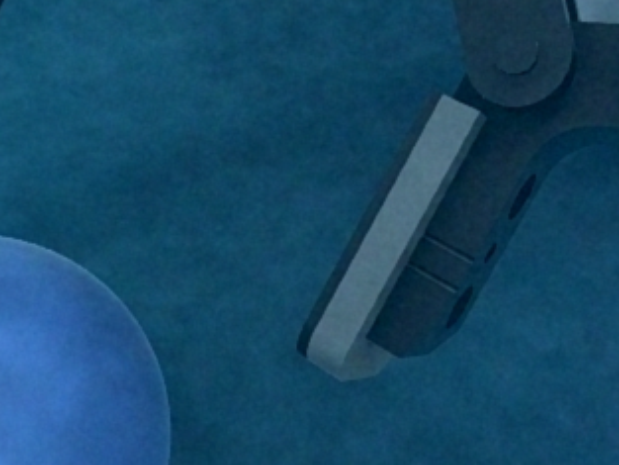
[INFO] depth at the point at [618, 20]: 25.2 cm
[INFO] depth at the point at [315, 169]: 24.7 cm
[INFO] front-most of the point at [321, 285], the point at [376, 279]: the point at [376, 279]
